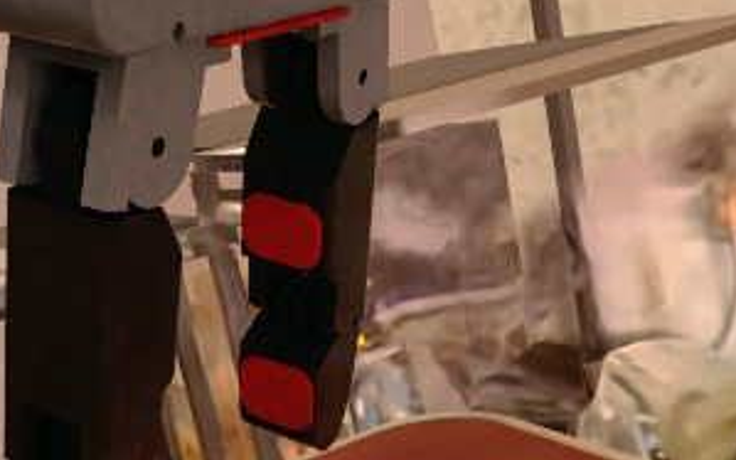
> Distance of the point at (311,298) from the lens (inches)? Reply in plain English.
17.6 in, roughly.
> What depth would a depth sensor at the camera report for the point at (249,156) (inches)? Reply in plain English.
Around 16.7 in.
> I'd like to know the distance between the point at (129,227) and the point at (363,1). I need it in inches. Reply in plain English.
Straight line: 5.3 in.
> What is the direct line distance between the point at (57,232) and the point at (119,276) (inches)? Reply in plain English.
Close to 0.8 in.
